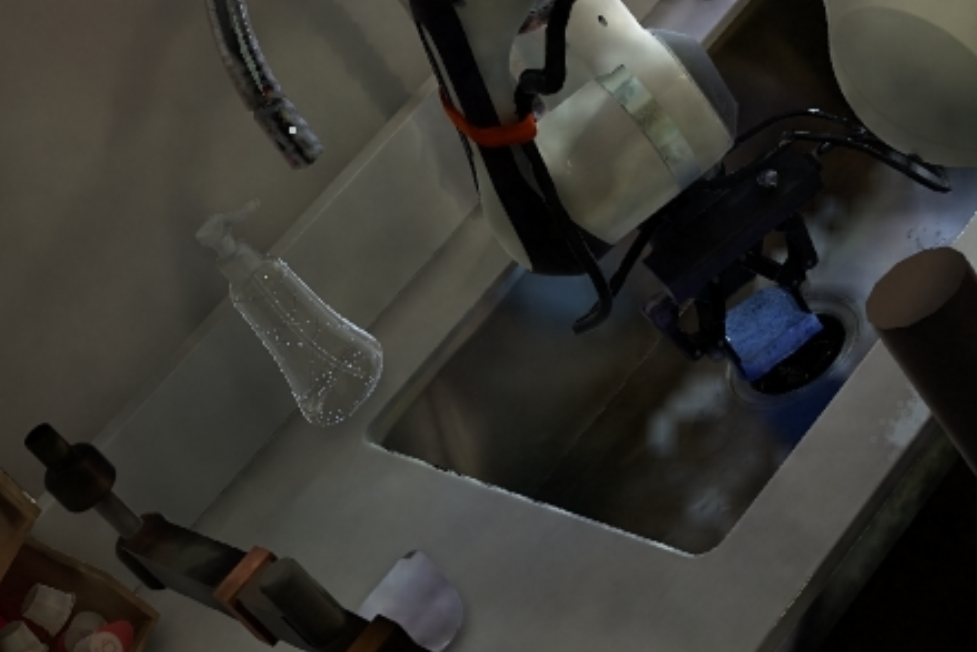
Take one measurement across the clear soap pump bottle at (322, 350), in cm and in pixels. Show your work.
True size ~ 14.1 cm
Opposite edges: (261, 253), (358, 407)
Size in pixels = sqrt((358 - 261)**2 + (407 - 253)**2) = 182 px
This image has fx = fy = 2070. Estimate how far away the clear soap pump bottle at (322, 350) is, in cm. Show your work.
Distance from the camera = focal length * true size / size in pixels = 2070 * 14.1 / 182 = 160.4 cm
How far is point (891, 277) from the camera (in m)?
0.616
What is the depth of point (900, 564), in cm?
128.5
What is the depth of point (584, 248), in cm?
133.0
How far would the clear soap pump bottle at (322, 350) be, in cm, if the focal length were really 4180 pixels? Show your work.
Distance from the camera = focal length * true size / size in pixels = 4180 * 14.1 / 182 = 323.8 cm
